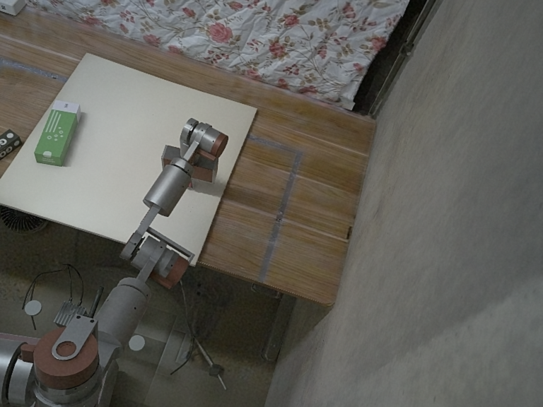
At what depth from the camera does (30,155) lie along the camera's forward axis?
1536 millimetres

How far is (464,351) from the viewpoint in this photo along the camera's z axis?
0.630 m

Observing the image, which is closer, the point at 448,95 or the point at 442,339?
the point at 442,339

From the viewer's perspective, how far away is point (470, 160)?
83.3 centimetres

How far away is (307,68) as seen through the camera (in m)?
1.777

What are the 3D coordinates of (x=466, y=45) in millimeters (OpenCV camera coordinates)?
(413, -334, 1086)

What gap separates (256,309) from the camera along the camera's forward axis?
91.71 inches

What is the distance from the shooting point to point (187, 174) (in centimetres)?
123.0

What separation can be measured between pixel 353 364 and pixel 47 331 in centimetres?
154.3

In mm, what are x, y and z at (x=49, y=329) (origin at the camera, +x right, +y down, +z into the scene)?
(-924, 526, 2143)

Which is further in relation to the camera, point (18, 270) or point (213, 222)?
point (18, 270)

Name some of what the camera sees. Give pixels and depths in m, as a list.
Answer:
- green package [67, 124]: 1.551 m

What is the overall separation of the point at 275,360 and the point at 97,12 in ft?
5.064

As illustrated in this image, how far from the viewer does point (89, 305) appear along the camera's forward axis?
2218 mm

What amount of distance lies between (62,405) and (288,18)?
4.179ft

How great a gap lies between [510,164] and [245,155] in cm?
107.7

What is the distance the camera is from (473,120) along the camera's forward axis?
88.7 cm
